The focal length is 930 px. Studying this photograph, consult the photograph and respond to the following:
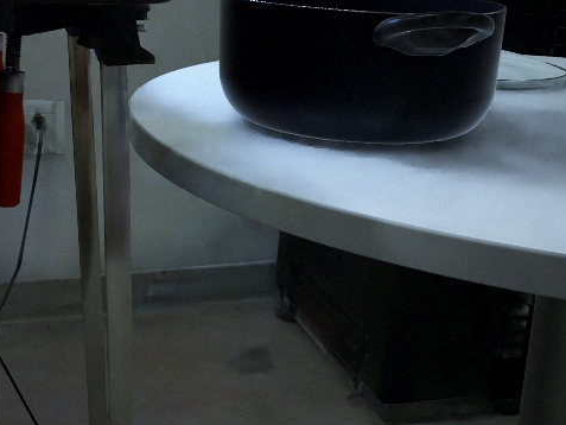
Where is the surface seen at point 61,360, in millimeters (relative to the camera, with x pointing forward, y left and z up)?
(1946, 464, -309)

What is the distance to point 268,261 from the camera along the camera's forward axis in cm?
229.6

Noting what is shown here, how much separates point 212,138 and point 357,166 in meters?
0.128

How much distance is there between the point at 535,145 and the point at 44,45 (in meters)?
1.417

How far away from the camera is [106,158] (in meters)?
0.662

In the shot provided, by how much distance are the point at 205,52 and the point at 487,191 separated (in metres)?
1.538

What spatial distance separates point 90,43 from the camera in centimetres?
62.4

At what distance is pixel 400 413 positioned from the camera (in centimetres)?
174.7

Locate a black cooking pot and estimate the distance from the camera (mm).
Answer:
(447, 69), 706 mm

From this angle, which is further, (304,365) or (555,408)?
(304,365)

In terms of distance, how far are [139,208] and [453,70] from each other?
1.504m

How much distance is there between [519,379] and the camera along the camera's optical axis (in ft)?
5.966

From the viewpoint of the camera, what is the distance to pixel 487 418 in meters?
1.802

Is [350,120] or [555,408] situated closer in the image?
[350,120]

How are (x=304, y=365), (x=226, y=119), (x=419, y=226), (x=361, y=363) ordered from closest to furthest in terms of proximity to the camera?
(x=419, y=226)
(x=226, y=119)
(x=361, y=363)
(x=304, y=365)

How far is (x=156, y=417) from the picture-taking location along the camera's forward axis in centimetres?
174.4

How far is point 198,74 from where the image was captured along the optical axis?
3.373 feet

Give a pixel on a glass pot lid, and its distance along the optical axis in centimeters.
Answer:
(542, 75), 105.6 centimeters

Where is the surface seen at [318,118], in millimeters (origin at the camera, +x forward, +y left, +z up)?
(711, -27, 72)
